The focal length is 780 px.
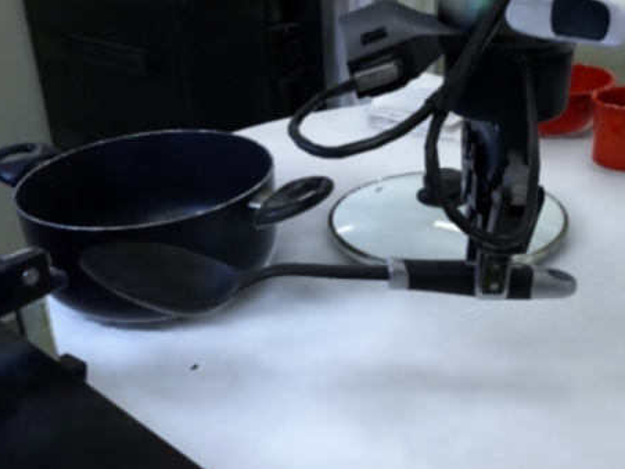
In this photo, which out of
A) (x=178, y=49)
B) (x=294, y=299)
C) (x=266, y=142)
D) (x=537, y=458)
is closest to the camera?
(x=537, y=458)

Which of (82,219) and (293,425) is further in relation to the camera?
(82,219)

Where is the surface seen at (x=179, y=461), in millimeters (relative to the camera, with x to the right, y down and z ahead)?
(-56, 95, 325)

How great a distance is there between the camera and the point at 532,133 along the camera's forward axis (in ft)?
1.309

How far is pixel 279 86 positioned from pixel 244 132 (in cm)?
38.4

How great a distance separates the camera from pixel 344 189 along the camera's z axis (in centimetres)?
93.5

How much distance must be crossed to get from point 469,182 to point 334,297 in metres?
0.231

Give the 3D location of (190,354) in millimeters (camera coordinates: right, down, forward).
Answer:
(-102, 100, 645)

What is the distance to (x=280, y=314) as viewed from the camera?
2.269 feet

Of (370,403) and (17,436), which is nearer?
(17,436)

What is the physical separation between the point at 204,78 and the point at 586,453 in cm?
103.1

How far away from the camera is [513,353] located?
0.617 m

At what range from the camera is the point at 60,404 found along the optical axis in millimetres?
365

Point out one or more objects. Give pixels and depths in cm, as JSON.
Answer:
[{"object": "cooking spoon", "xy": [176, 283], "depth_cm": 55.7}]

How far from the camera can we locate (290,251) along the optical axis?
0.799m

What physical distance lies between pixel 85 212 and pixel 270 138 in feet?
1.197

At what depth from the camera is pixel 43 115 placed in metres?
1.856

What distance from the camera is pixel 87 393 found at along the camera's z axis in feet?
1.217
